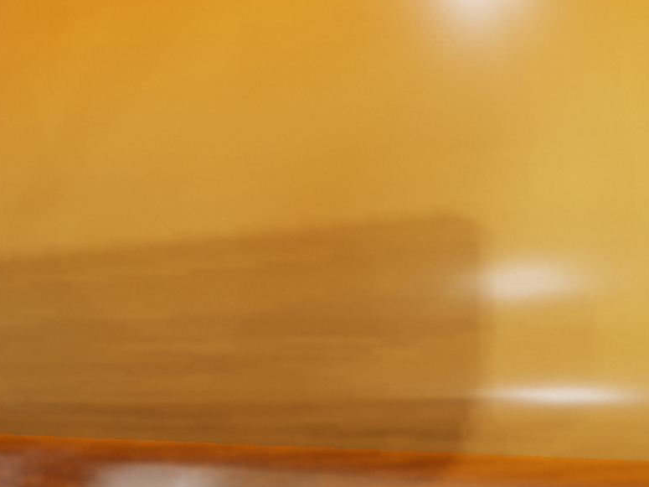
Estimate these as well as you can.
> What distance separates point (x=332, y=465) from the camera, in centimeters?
2.2 cm.
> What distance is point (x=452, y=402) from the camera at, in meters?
0.019 m.
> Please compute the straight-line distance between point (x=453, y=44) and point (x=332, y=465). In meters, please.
0.017 m.
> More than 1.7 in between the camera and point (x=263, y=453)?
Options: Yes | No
No
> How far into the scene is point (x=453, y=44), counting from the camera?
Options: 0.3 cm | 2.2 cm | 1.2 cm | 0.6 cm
2.2 cm
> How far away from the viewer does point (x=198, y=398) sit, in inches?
0.9 in.
